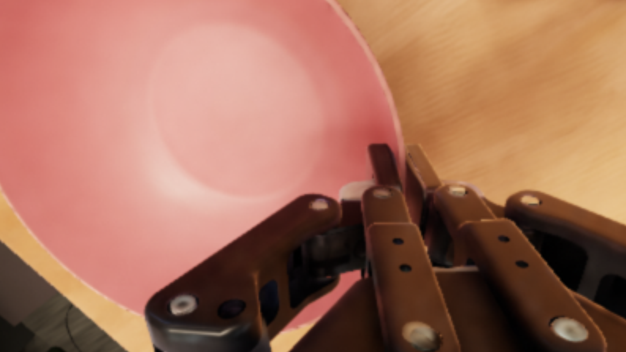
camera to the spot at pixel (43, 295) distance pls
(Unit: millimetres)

1453

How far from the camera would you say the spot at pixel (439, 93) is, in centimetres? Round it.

23

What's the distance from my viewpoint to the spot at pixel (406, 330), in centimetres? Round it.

7

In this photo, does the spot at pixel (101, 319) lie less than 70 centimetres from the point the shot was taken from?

yes

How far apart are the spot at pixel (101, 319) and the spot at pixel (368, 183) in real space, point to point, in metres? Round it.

0.31

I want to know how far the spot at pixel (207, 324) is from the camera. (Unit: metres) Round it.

0.08

